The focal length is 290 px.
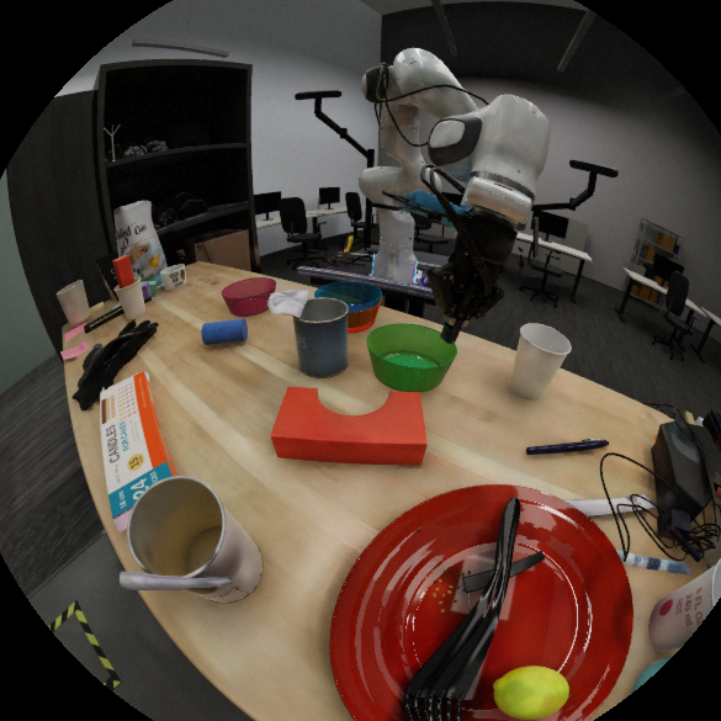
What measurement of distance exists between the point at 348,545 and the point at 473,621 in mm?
121

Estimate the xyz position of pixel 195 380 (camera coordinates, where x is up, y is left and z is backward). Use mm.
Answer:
(-28, 249, -384)

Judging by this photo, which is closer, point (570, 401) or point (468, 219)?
point (468, 219)

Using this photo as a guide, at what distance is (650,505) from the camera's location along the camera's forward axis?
0.587 ft

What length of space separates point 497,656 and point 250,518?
0.795ft

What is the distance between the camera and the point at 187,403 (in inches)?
13.50

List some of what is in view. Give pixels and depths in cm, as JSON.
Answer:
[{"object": "black glove", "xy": [90, 393], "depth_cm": 33.0}, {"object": "black fork", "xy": [451, 646], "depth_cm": 11.9}, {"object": "pink bowl", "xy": [249, 292], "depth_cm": 61.5}, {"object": "green bowl", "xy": [418, 360], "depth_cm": 41.7}]

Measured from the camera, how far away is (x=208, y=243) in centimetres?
124.2

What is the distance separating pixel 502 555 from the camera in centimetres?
16.8

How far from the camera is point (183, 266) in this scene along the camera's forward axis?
717 millimetres

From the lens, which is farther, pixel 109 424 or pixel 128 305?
pixel 128 305

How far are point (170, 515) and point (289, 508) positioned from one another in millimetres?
108

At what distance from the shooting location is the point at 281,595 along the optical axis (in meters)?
0.167

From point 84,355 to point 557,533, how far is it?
2.823 feet

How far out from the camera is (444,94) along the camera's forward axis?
342 millimetres

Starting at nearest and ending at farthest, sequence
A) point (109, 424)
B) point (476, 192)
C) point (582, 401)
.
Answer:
point (476, 192)
point (109, 424)
point (582, 401)

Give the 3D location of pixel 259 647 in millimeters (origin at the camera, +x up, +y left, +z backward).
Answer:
(-212, 79, -128)

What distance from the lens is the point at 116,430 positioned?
25.8 cm
